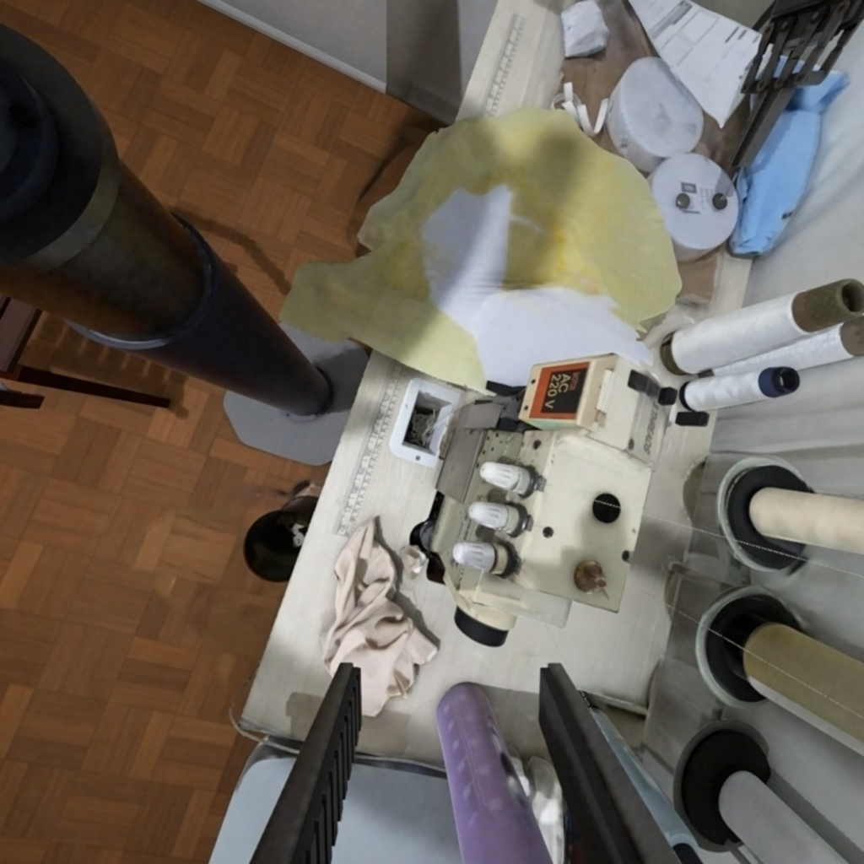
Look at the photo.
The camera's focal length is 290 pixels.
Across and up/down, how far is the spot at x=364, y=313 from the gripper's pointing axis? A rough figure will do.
Aligning the claw with the spot at x=364, y=313 in the end effector's frame takes 9cm left and 21cm up.
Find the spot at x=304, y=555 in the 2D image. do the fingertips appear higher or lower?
In the 2D image, the fingertips appear lower than the spot at x=304, y=555.
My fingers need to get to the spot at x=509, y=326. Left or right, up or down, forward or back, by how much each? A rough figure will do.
Move the gripper 8cm right, 19cm up and 23cm forward.
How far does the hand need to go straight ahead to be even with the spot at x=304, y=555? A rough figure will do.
I'd say 26cm.
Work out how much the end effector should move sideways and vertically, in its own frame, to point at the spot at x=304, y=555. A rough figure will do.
In the end effector's frame, pointing the fingers straight at the spot at x=304, y=555 calls for a shift of 17cm left and 9cm down.
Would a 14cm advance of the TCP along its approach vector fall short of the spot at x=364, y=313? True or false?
true
